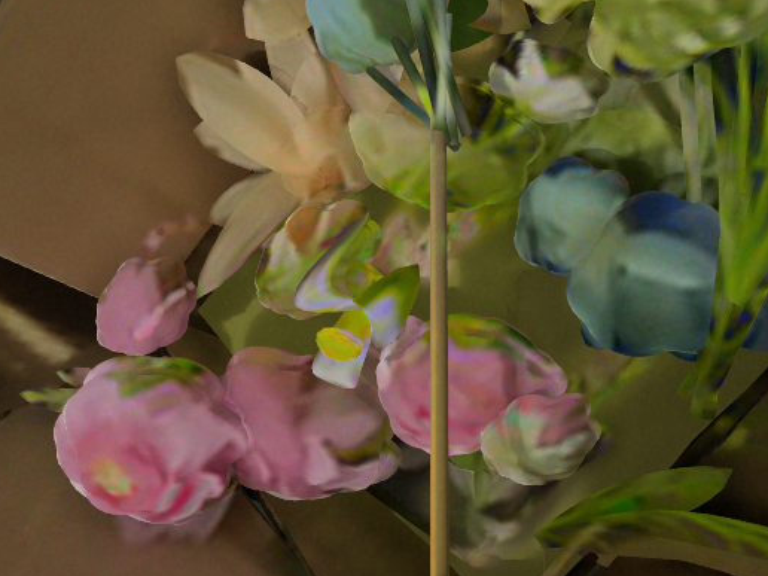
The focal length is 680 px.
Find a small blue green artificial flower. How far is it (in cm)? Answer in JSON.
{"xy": [658, 280], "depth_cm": 13.8}
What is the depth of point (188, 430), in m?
0.153
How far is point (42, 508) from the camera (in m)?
0.186
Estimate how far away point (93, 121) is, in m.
0.184
